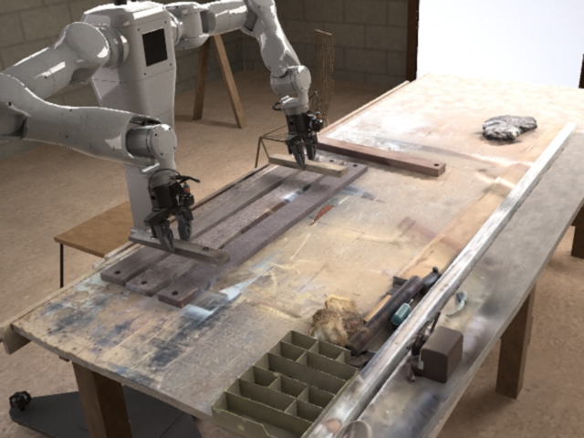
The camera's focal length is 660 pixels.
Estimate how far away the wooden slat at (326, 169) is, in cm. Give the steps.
True span ≈ 13.3 cm
Edges: (304, 165), (348, 173)
Span in the image = √((348 - 304)² + (173 - 165)²) = 45 px
Distance from the camera = focal length · true span / span in the image = 660 · 13.3 / 45 = 195.1 cm
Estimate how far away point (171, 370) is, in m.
1.239
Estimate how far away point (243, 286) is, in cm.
149.1
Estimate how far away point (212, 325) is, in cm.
136.2
